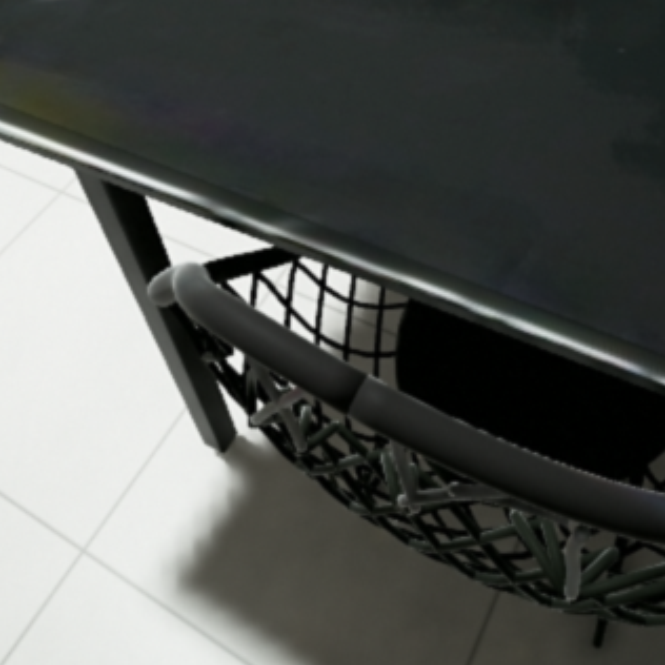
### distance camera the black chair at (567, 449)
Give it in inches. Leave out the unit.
27.0

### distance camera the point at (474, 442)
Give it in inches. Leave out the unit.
11.8

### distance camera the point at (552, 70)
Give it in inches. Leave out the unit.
17.6

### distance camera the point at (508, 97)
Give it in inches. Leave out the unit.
17.2

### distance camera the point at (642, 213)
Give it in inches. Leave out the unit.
15.0

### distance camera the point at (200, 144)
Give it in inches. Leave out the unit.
17.2

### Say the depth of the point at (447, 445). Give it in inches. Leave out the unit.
11.8

